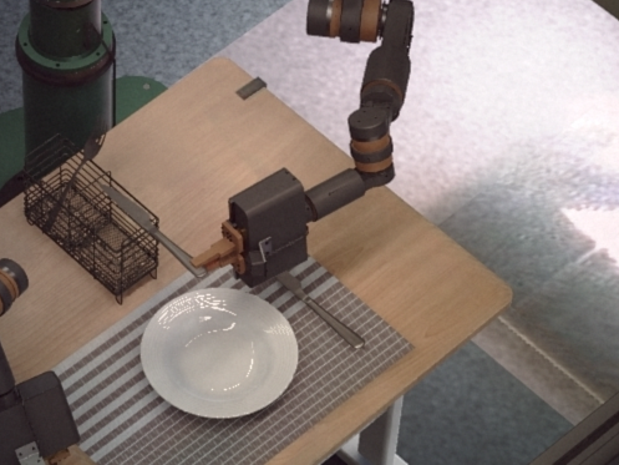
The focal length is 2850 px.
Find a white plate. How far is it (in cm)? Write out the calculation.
Pixel: (236, 338)
Edges: (140, 352), (297, 352)
Size in the image = 297 − 140 = 157 px
Actual size ≈ 20.9 cm
Distance from the camera = focal length × actual size ÷ size in the image = 2850 × 20.9 ÷ 157 = 379.4 cm
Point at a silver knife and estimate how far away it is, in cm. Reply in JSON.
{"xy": [182, 258], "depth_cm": 362.9}
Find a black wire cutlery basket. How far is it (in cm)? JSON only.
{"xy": [59, 231], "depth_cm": 389.1}
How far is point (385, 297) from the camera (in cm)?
392.1
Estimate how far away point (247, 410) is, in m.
3.75
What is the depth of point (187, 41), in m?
5.01
